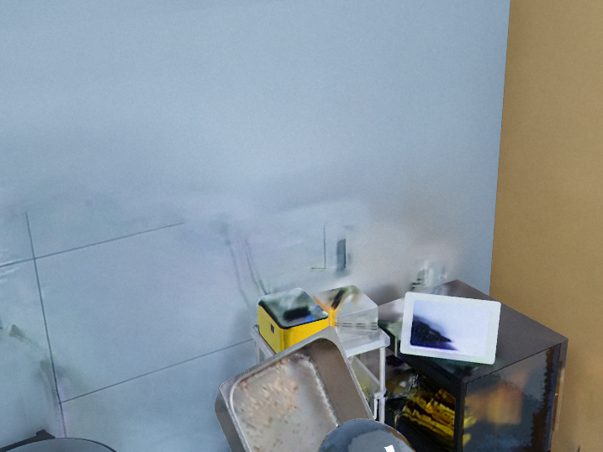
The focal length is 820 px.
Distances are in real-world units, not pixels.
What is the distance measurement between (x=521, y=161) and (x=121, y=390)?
1.393m

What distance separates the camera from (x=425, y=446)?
233.7 cm

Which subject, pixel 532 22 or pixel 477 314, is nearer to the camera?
pixel 477 314

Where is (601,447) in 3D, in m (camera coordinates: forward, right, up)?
(2.559, 0.950, -0.701)

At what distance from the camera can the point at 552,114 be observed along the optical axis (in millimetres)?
2434

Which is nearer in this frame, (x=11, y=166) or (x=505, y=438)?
(x=11, y=166)

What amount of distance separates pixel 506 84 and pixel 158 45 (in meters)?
1.158

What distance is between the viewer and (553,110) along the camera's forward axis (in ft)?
7.957

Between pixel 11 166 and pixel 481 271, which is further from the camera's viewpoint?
pixel 481 271

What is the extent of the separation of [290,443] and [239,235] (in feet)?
2.234

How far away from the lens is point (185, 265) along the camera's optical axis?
7.108 ft

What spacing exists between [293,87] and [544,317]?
1.151 metres

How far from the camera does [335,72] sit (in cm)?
222.9

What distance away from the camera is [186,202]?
6.920 ft

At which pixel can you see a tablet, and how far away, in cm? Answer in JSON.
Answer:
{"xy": [450, 318], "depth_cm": 220.9}

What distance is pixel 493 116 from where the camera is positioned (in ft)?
8.526

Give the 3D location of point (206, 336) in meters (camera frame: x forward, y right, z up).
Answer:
(2.274, -0.262, -0.305)

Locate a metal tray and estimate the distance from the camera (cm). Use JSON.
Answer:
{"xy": [281, 414], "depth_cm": 172.7}

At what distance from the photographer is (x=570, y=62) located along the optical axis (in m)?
2.333
